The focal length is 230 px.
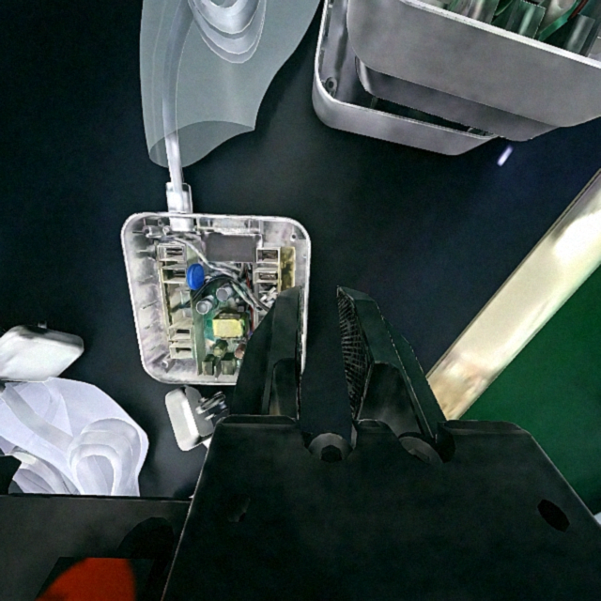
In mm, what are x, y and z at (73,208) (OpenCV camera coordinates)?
(-139, -56, 141)

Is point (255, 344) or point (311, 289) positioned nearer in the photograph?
point (255, 344)

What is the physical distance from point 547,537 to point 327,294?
0.470ft

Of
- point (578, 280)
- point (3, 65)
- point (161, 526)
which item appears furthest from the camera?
point (578, 280)

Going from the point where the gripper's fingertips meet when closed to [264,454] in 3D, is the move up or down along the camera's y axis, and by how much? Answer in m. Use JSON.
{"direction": "down", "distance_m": 0.019}

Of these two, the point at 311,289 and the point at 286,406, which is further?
the point at 311,289

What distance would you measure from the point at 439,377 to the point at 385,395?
14.9cm

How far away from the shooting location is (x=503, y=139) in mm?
136

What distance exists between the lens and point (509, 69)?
2.64 inches

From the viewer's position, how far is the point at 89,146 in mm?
133

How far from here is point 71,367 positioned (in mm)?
171

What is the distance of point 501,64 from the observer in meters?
0.066

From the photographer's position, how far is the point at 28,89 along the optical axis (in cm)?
12.5

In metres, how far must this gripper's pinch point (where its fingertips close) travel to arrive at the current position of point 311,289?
0.054

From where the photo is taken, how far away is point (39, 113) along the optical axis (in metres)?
0.128

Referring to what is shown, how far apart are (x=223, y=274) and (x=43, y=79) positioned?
13.9cm

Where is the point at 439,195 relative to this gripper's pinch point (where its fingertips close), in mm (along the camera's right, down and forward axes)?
(80, -61, 39)

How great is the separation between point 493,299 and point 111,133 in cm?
26.1

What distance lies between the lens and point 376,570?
0.016 m

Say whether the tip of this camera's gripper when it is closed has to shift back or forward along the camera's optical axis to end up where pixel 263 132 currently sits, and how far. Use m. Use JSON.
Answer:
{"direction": "forward", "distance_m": 0.028}

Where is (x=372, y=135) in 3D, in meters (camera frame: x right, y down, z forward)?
(0.040, -0.092, 0.129)

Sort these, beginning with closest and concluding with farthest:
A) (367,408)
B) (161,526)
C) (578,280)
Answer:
(161,526) → (367,408) → (578,280)

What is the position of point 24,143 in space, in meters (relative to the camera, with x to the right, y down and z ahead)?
(-0.157, -0.090, 0.132)

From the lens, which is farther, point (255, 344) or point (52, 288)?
point (52, 288)

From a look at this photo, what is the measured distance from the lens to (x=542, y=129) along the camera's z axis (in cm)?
9.9

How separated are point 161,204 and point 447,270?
0.624 feet

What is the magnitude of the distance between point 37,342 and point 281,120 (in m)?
0.194
